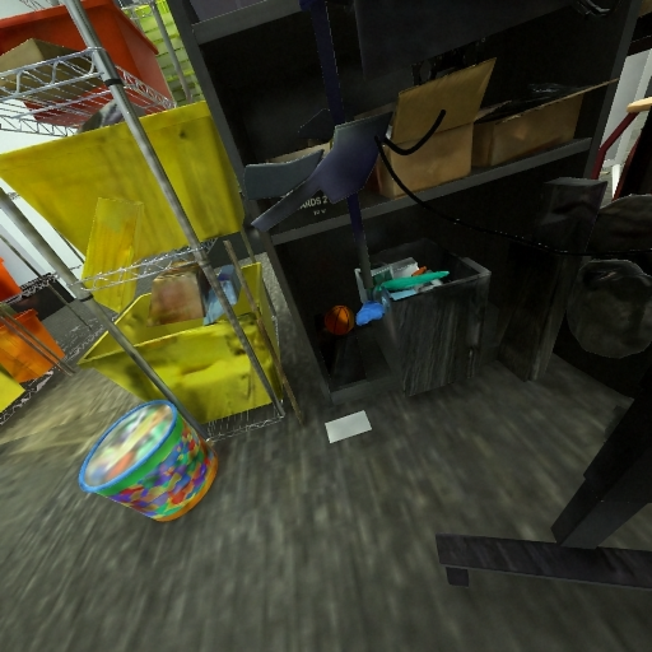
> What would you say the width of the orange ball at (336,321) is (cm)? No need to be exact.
11 centimetres
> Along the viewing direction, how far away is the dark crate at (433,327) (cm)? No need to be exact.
77 centimetres
